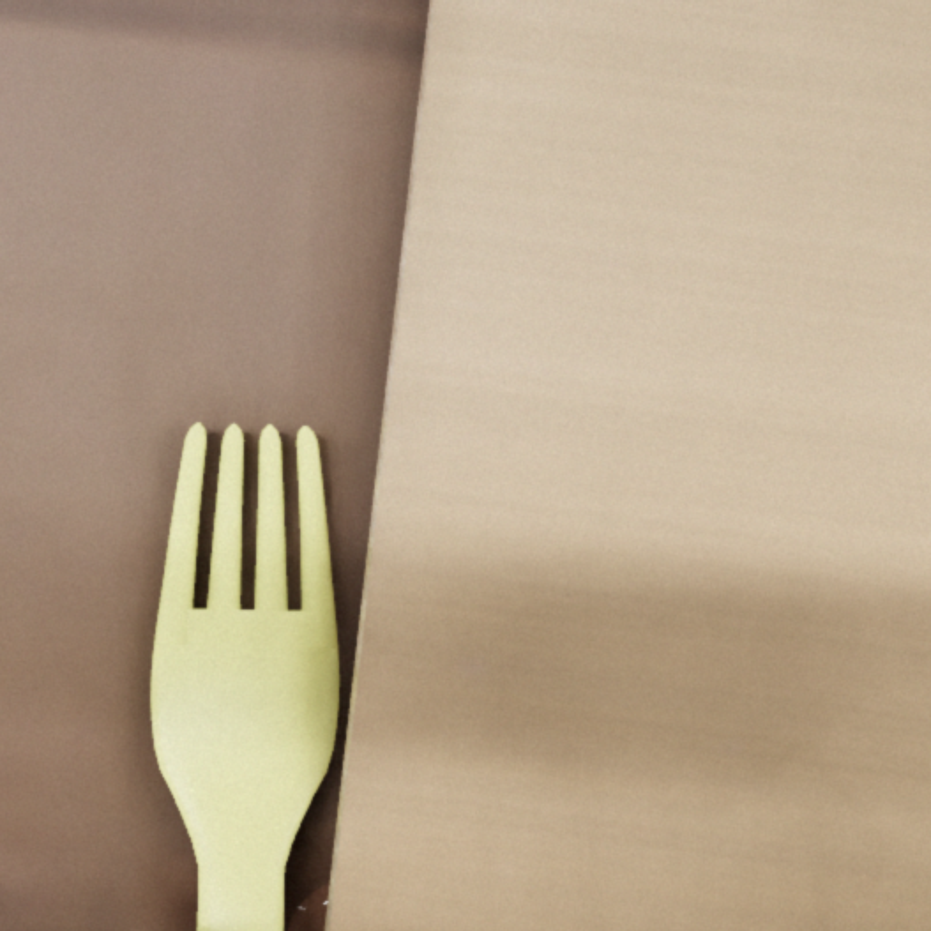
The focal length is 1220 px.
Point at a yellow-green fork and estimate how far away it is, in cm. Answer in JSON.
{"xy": [235, 771], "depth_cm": 17.8}
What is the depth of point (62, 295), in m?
0.18
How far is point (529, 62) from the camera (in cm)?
16.3
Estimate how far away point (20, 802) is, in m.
0.19
